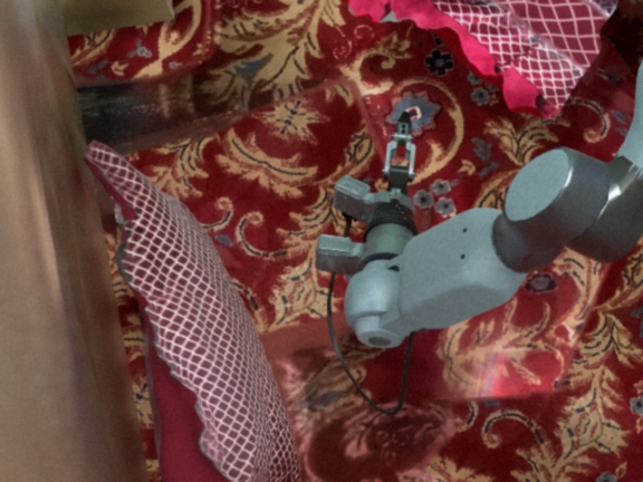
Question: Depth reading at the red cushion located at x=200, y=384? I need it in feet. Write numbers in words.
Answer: Five feet

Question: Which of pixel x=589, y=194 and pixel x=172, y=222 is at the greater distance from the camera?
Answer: Pixel x=172, y=222

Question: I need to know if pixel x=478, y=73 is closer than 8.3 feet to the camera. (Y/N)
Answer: Y

